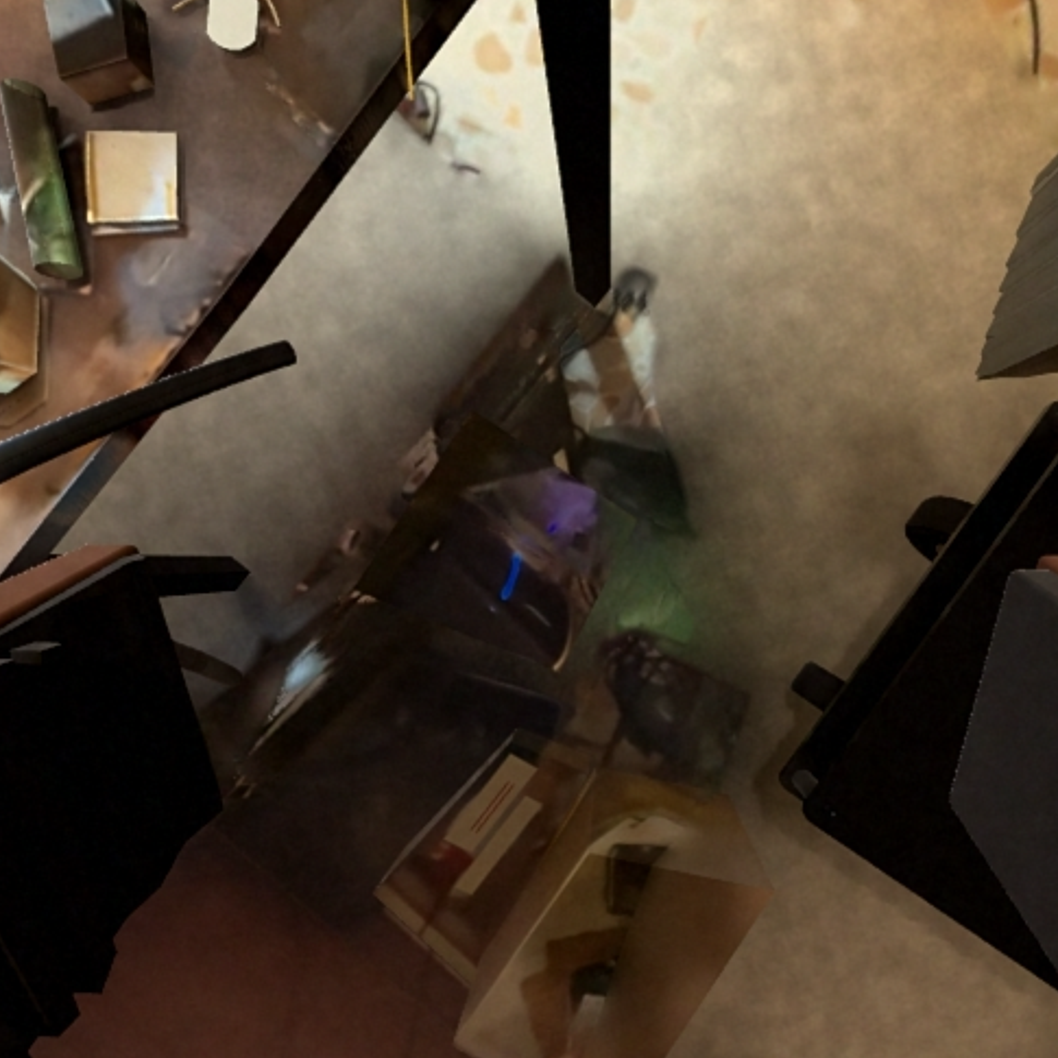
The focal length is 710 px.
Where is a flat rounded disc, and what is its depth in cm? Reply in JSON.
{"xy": [230, 27], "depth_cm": 28.0}
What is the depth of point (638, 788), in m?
0.936
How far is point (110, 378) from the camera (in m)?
0.295
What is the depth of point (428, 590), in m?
0.711
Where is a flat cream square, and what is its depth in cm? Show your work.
Pixel: (114, 193)
Edges: (87, 176), (178, 176)
Span in pixels = 178 − 87 = 91 px
Physical span ≈ 3.6 cm
Depth = focal length × physical span / span in pixels = 710 × 3.6 / 91 = 28.1 cm
